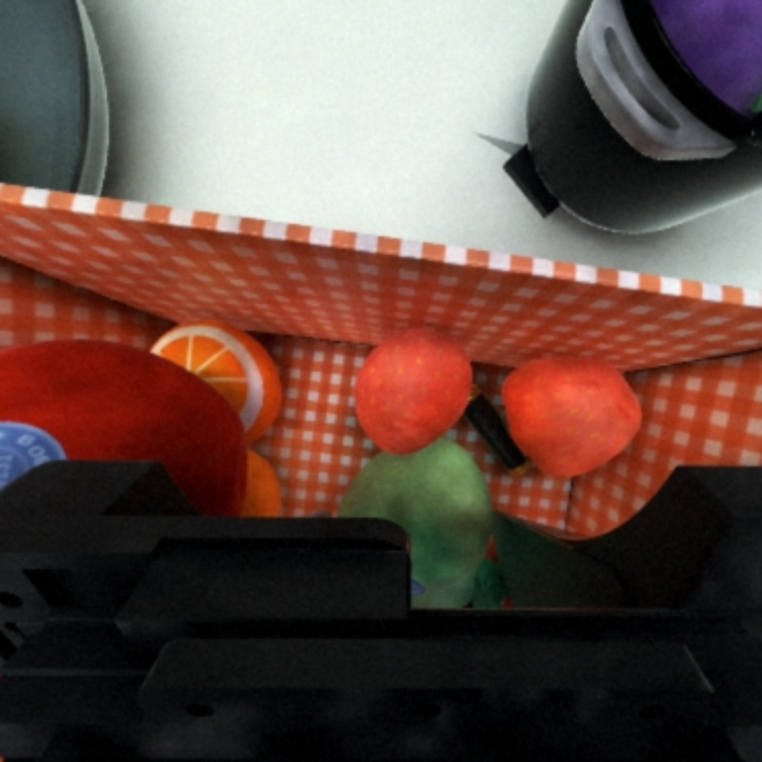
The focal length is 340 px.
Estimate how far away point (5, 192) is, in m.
0.075
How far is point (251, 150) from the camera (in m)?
0.171
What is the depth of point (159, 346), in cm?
13.9
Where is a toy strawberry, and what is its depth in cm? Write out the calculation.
Location: (561, 424)
Edge pixels: (515, 445), (620, 375)
Apparent size = √((620 − 515)² + (445 − 375)²) = 126 px
True size ≈ 4.9 cm
Distance from the camera = focal length × true size ÷ apparent size = 340 × 4.9 ÷ 126 = 13.2 cm
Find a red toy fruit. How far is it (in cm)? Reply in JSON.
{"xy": [420, 366], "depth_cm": 12.1}
